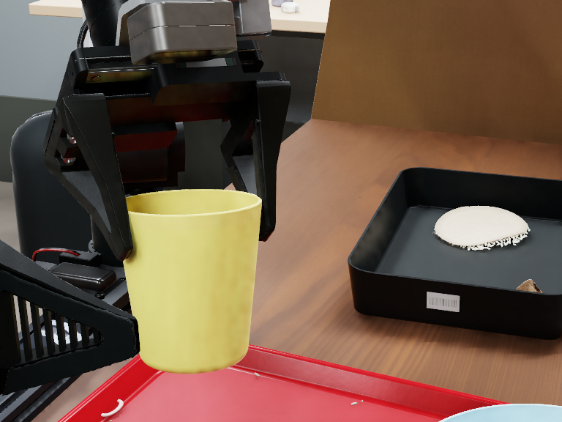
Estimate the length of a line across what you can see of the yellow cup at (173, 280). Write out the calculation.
Actual size ≈ 6.5 cm
Edge pixels: (125, 278), (254, 284)
Size in pixels = √((254 − 125)² + (284 − 278)²) = 129 px
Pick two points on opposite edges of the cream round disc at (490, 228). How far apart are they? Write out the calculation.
Actual size ≈ 9.0 cm
Edge pixels: (434, 228), (529, 228)
Size in pixels = 529 − 434 = 95 px
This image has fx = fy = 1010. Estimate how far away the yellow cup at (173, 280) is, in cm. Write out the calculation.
Depth = focal length × actual size / size in pixels = 1010 × 6.5 / 129 = 50.9 cm
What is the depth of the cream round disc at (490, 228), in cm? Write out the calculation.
Depth = focal length × actual size / size in pixels = 1010 × 9.0 / 95 = 95.7 cm
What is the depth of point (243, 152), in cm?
56.8
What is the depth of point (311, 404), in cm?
70.5
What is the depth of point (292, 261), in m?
0.941
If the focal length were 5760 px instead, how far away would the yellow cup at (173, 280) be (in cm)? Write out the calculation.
Depth = focal length × actual size / size in pixels = 5760 × 6.5 / 129 = 290.2 cm
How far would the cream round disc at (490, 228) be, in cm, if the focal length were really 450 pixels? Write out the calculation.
Depth = focal length × actual size / size in pixels = 450 × 9.0 / 95 = 42.6 cm
